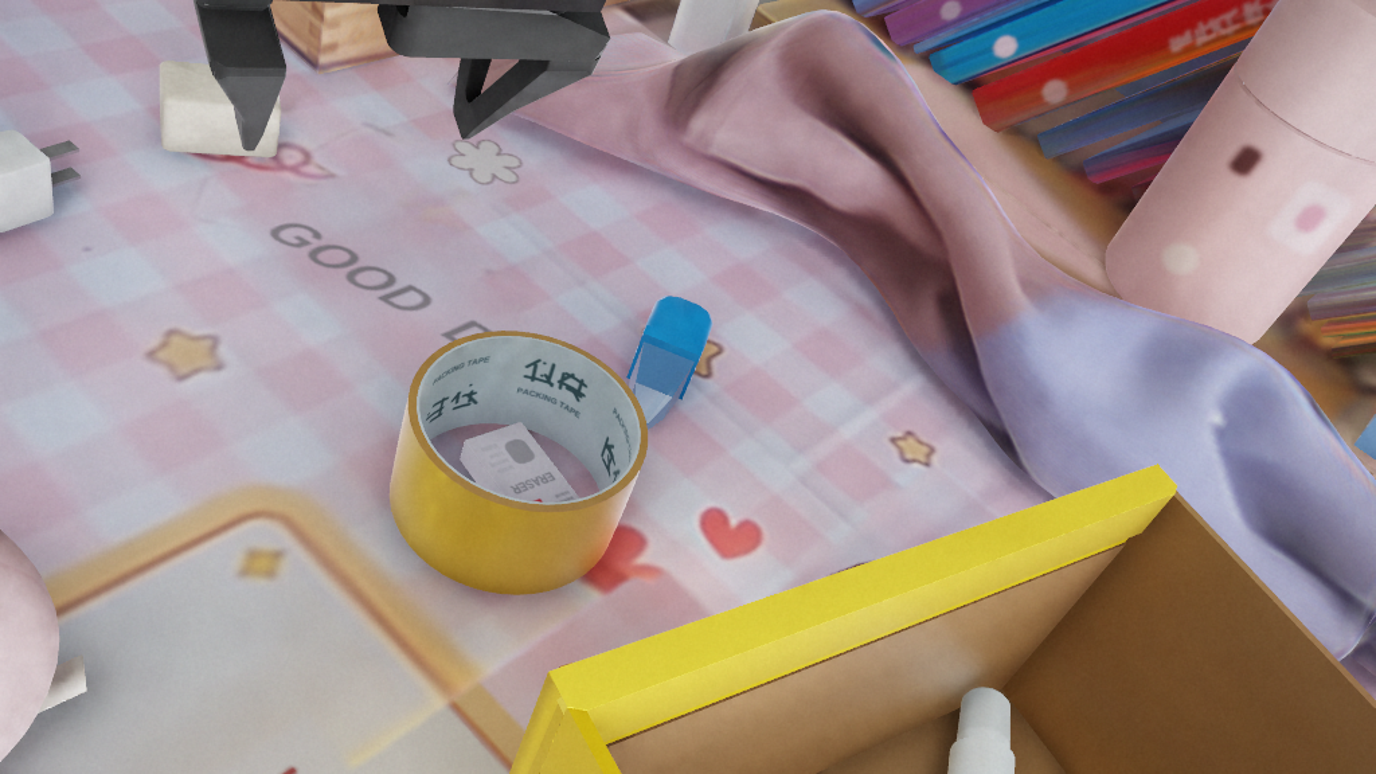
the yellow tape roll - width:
7.8 cm.
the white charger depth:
45.1 cm.
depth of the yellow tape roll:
38.6 cm.
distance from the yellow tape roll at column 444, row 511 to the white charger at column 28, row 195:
21.4 cm.
